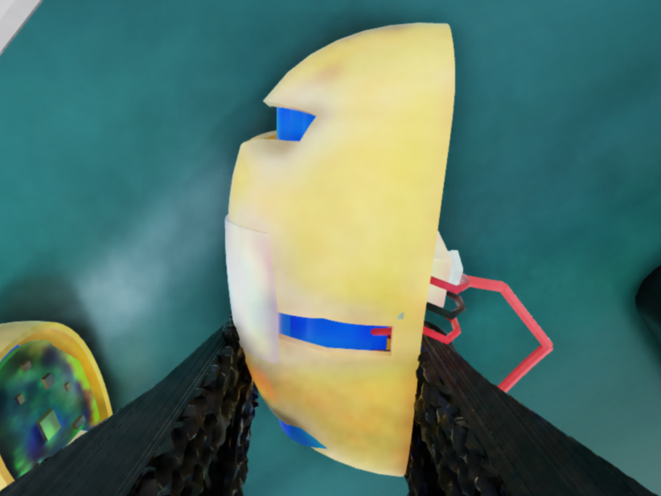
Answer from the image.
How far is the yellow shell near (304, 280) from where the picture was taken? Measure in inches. 2.7 in
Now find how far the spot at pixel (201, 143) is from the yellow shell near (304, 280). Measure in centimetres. 4.1 cm
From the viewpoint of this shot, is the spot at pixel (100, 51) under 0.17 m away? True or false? True
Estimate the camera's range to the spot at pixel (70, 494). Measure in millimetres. 43 mm
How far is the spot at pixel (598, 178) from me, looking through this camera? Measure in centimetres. 9.6 cm
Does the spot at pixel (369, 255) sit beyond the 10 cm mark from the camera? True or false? False
